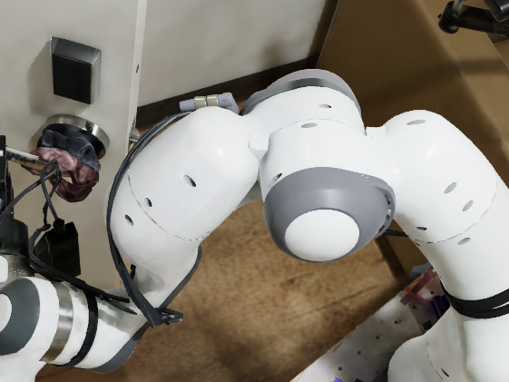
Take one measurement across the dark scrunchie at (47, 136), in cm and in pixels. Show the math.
Physical size ≈ 7.8 cm
Edge pixels: (41, 135), (96, 157)
Size in pixels = √((96 − 41)² + (157 − 135)²) = 59 px
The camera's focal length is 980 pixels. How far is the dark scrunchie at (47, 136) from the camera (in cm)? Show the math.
Distance from the camera = focal length × physical size ÷ size in pixels = 980 × 7.8 ÷ 59 = 129.6 cm
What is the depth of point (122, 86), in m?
1.207
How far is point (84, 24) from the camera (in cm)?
111.5
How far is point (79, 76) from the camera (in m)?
1.174
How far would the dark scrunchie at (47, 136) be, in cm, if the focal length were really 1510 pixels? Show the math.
Distance from the camera = focal length × physical size ÷ size in pixels = 1510 × 7.8 ÷ 59 = 199.6 cm
